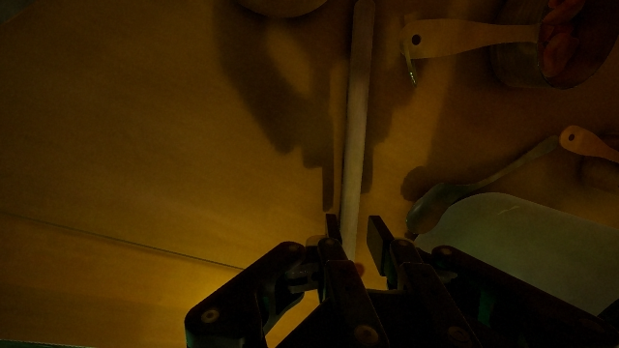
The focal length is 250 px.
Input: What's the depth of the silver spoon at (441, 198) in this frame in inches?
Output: 8.1 inches
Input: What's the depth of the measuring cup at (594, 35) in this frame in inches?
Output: 6.8 inches
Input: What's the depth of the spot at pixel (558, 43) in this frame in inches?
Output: 6.7 inches
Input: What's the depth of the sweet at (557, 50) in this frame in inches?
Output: 6.8 inches
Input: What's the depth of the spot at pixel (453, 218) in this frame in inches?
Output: 7.6 inches
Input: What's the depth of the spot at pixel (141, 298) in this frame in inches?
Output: 6.4 inches
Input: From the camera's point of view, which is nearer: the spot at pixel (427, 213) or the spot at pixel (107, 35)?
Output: the spot at pixel (107, 35)
